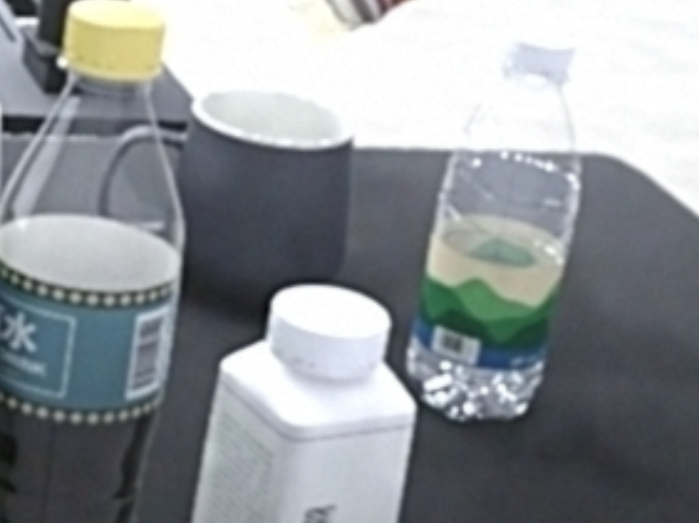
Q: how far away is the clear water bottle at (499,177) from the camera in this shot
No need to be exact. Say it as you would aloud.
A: One hundred three centimetres
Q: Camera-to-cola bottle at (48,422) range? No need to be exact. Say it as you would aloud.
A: Seventy-four centimetres
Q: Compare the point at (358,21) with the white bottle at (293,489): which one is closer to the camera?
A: The white bottle at (293,489)
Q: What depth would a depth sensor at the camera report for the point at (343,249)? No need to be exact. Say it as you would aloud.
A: One hundred sixteen centimetres
